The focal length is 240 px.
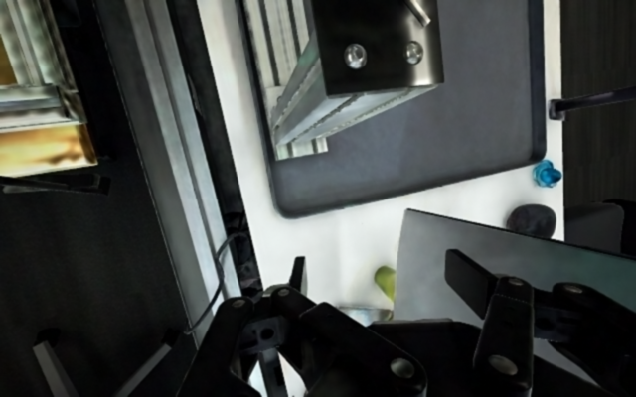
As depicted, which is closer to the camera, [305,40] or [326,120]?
[326,120]

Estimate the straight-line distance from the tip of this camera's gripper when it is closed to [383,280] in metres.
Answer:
0.31

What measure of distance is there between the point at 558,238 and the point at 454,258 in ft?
2.42

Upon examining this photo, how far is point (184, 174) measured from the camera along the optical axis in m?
0.49

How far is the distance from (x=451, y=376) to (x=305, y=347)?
0.05 metres

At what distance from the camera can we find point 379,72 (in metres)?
0.14

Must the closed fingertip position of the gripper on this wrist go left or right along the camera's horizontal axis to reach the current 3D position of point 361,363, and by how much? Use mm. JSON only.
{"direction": "left", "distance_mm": 24}

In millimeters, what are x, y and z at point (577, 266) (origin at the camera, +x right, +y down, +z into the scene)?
(181, 47, 169)

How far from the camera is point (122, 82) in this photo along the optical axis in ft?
1.85

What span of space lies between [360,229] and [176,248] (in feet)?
1.59

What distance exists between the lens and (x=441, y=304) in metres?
0.28

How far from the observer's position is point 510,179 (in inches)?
21.96

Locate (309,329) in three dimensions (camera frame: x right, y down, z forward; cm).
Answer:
(-0.3, 4.4, 8.2)

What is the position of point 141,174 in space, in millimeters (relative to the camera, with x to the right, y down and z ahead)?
(-677, -93, 932)

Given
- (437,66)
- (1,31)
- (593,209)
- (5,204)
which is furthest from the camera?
(593,209)

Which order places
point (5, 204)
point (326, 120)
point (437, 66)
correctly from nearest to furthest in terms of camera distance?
point (437, 66)
point (326, 120)
point (5, 204)

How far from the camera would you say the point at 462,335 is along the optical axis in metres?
0.08

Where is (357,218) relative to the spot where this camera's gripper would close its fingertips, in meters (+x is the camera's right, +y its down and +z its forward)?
(0.037, -0.002, 0.288)

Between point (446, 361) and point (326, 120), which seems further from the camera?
point (326, 120)

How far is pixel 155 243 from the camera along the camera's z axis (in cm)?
97.0

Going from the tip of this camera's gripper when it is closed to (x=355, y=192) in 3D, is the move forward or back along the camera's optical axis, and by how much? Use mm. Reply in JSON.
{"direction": "forward", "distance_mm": 279}

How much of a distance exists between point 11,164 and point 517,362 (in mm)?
514

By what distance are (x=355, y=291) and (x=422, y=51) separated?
0.42 m

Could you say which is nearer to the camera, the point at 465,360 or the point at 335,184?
the point at 465,360

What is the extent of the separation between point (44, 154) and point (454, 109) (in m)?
0.67

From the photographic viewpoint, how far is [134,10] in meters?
0.44

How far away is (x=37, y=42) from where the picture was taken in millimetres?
275
